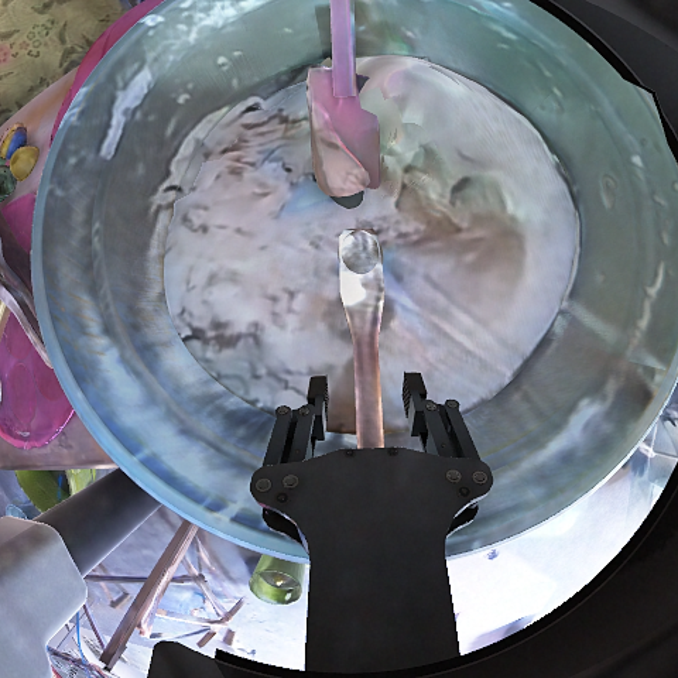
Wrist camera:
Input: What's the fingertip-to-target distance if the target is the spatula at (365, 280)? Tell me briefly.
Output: Looks like 8.5 cm.
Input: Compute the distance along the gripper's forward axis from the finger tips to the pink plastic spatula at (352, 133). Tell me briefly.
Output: 14.9 cm in the pointing direction.
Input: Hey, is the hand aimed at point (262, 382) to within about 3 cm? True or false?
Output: False.
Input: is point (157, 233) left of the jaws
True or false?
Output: True.
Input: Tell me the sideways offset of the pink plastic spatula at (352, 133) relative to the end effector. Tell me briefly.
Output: Estimate: 0.5 cm to the left.
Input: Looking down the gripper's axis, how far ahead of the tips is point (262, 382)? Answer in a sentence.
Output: It's 4.1 cm.
